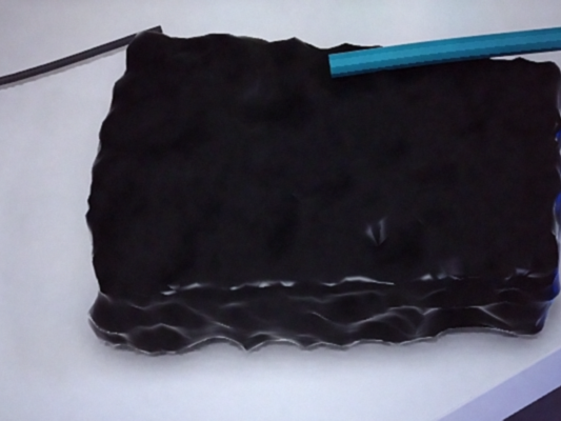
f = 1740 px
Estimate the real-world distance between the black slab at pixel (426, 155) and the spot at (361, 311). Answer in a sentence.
The estimated distance from the spot at (361, 311) to the black slab at pixel (426, 155) is 7.2 centimetres.

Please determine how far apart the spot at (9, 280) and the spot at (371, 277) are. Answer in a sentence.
The direct distance between the spot at (9, 280) and the spot at (371, 277) works out to 17.0 centimetres.

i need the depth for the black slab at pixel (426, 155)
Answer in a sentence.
The distance between the lens and the black slab at pixel (426, 155) is 69.6 centimetres.

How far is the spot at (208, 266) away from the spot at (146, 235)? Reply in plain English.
Straight-line distance, the spot at (208, 266) to the spot at (146, 235): 3.1 centimetres.

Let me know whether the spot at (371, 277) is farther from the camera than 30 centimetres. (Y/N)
Y.

